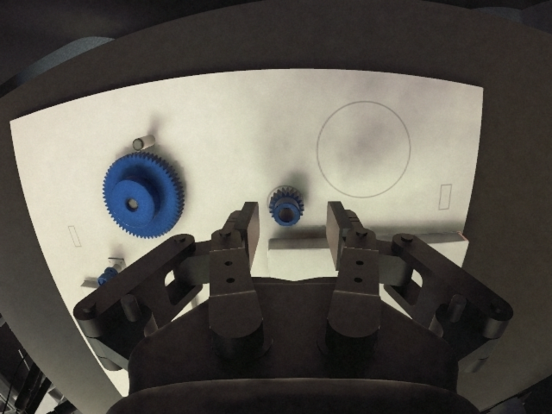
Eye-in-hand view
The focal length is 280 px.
<question>Is the large blue gear near (157,192) still farther away than 3.6cm along the line the tool tip is pointing?</question>
<answer>No.</answer>
<question>What would it take, sideways and vertically, for the arm to point at the large blue gear near (157,192)? Answer in cm. Round it. Just the number. Count left and down as positive.</question>
<answer>(+9, -1)</answer>
<question>How far left/right must the TCP travel to sit in line with point (467,380)? Answer in cm. Round it. Just the number. Use signs: + is left.</question>
<answer>-26</answer>
<question>Looking at the image, how far left or right of the fingertips is point (536,217)? Answer in cm. Round it. Just the number. Use signs: + is left.</question>
<answer>-24</answer>
